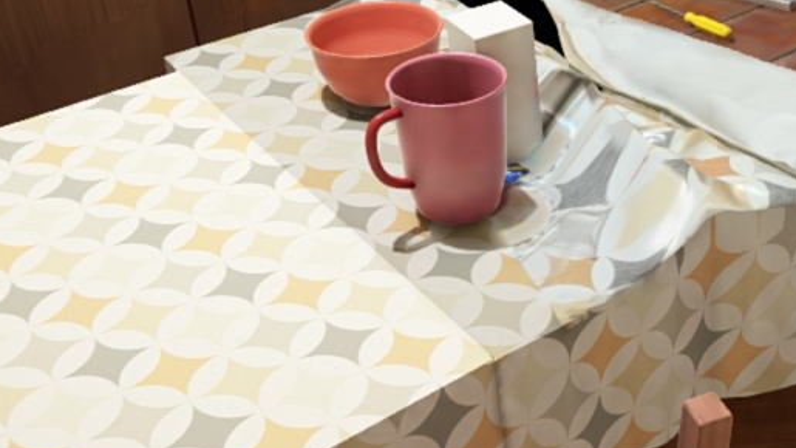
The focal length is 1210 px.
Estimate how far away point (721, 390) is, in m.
1.362
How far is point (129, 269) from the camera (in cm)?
124.4
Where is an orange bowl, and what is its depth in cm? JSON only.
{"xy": [343, 51], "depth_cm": 158.8}
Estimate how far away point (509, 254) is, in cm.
123.8
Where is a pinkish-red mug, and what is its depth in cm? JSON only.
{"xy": [472, 136], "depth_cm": 122.3}
